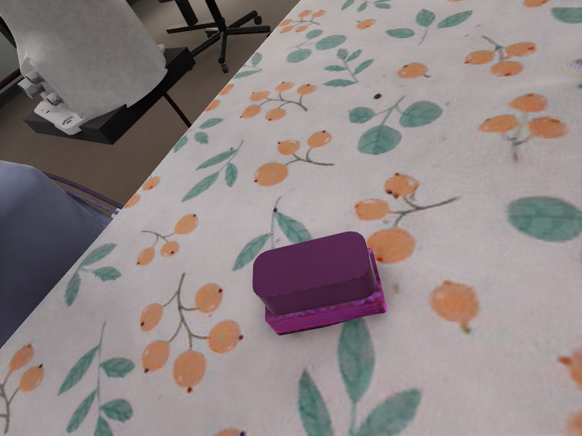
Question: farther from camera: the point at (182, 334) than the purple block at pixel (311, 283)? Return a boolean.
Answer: true

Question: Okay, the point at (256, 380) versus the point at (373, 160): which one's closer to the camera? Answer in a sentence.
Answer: Comparing how far the point at (256, 380) and the point at (373, 160) are from the camera, the nearer is the point at (256, 380).

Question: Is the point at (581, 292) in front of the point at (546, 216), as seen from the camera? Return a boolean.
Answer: true

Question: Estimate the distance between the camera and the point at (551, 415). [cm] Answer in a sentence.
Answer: The camera is separated from the point at (551, 415) by 14.4 cm.

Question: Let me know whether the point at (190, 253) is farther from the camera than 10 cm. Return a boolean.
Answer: true

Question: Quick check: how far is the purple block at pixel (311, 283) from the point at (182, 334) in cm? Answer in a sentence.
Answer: The 3D distance between the purple block at pixel (311, 283) and the point at (182, 334) comes to 10.5 cm.

